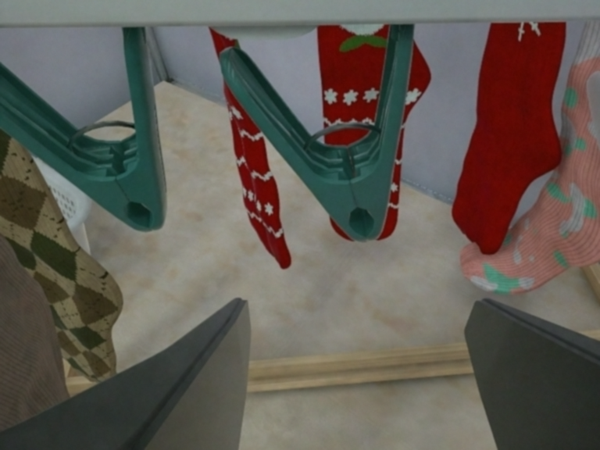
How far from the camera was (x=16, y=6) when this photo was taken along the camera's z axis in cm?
8.3

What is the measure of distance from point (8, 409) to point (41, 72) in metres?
0.827

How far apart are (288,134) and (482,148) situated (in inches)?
16.35

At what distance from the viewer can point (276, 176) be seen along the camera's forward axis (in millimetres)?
793

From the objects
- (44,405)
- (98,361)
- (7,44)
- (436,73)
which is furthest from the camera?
(7,44)

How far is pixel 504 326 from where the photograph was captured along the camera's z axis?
0.295 ft

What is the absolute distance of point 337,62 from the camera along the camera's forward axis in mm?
444

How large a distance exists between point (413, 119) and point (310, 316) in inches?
11.30

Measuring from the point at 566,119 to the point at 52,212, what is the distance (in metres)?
0.373

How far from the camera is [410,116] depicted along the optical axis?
0.687 metres

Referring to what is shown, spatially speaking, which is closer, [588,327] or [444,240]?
[588,327]

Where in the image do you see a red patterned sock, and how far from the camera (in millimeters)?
(259, 180), 490 millimeters

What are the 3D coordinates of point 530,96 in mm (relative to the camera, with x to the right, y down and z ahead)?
(177, -99, 407)

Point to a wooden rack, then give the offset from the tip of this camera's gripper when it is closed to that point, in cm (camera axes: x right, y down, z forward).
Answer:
(366, 362), offset (5.3, 11.6, 41.2)

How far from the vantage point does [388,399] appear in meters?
0.534

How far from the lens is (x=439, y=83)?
0.624 meters

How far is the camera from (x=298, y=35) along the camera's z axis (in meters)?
0.086

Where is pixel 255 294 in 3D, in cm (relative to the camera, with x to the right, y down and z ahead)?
(-5.5, 8.5, 64.5)
